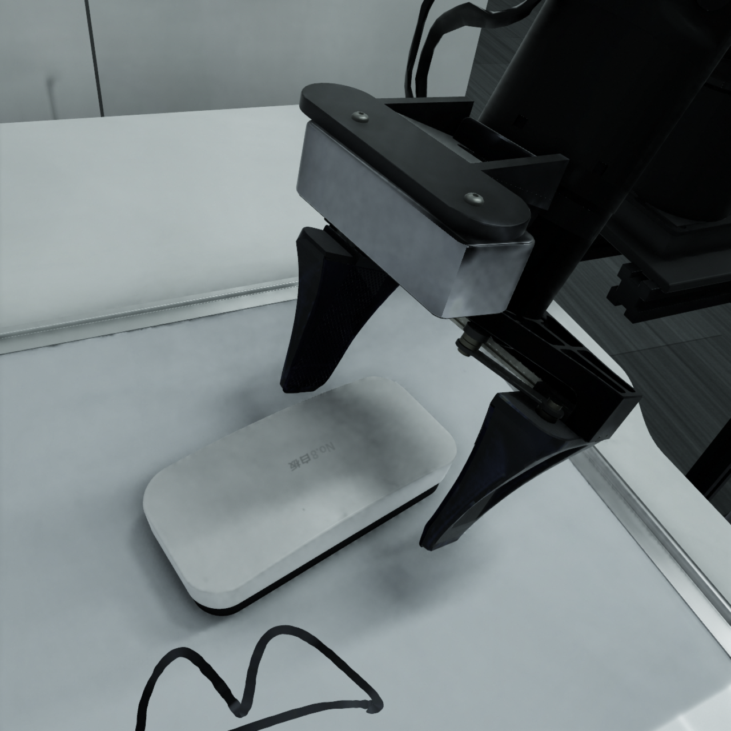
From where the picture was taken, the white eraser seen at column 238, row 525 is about 24.5cm away.
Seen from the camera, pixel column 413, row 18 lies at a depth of 63.9cm.
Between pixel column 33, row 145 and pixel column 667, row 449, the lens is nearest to pixel column 33, row 145.
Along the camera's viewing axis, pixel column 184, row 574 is 23.3cm out.
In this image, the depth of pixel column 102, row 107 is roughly 57.7cm.
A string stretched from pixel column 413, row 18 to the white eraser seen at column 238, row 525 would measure 56.5cm.
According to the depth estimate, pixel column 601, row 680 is 25.1cm from the camera.
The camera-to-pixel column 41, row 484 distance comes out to 27.8cm.
